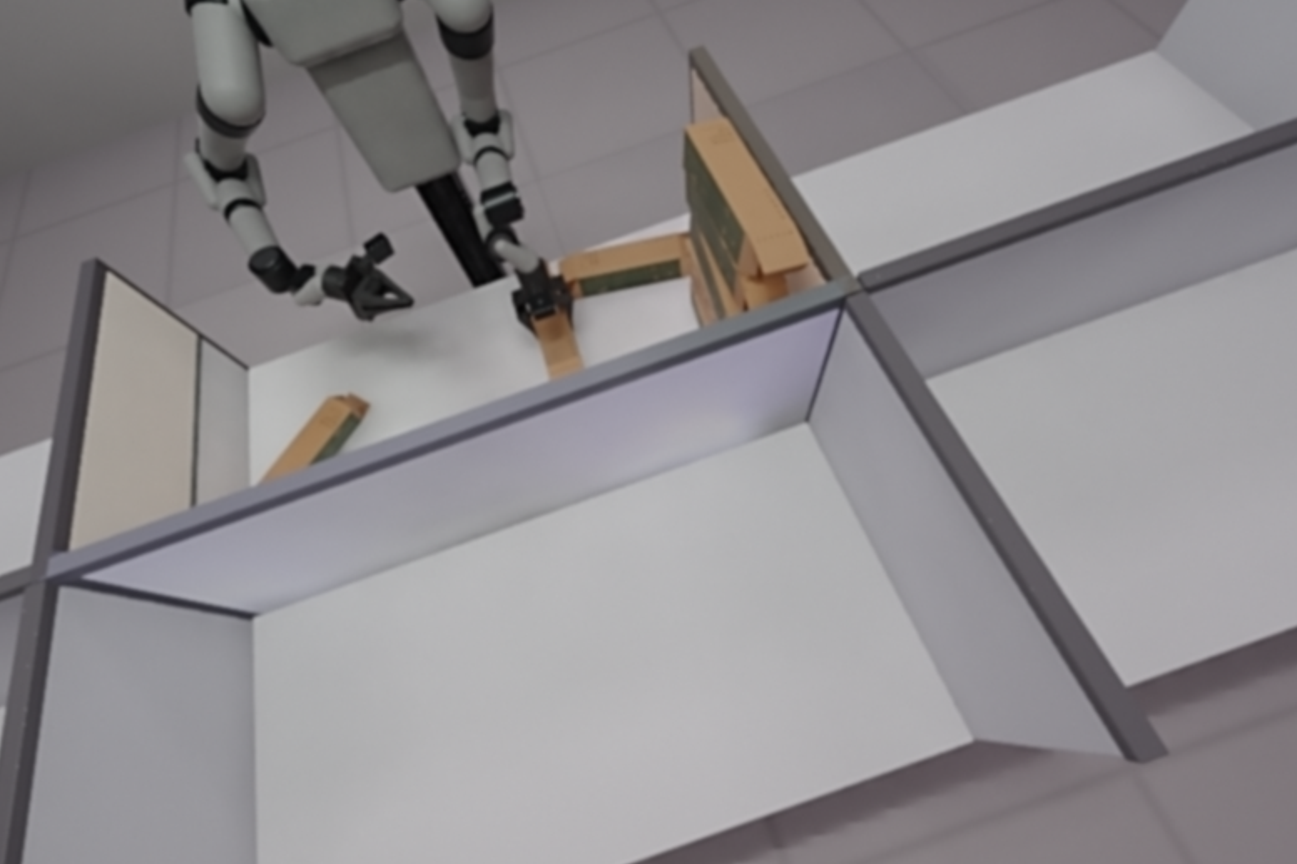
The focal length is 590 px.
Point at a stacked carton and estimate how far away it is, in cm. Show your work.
Location: (739, 189)
Opposite edges: (708, 216), (768, 184)
Size in pixels = sqrt((768 - 708)^2 + (216 - 184)^2) = 68 px
True size: about 8.9 cm
Depth = focal length * true size / size in pixels = 590 * 8.9 / 68 = 77.2 cm
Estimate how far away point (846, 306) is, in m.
0.705
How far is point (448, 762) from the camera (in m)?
0.862
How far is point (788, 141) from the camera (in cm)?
230.2
